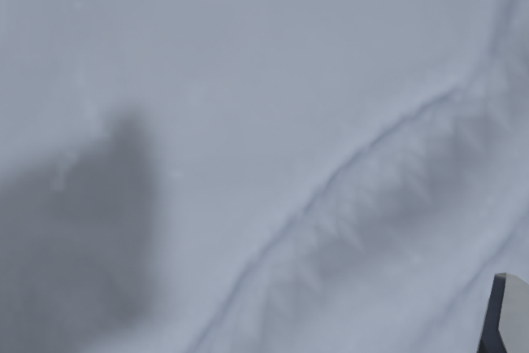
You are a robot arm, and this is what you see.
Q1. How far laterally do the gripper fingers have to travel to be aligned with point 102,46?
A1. left 3 centimeters

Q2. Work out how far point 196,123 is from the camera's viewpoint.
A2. about 35 centimeters

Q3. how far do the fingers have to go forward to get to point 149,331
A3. about 11 centimeters

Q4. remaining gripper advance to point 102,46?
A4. about 22 centimeters

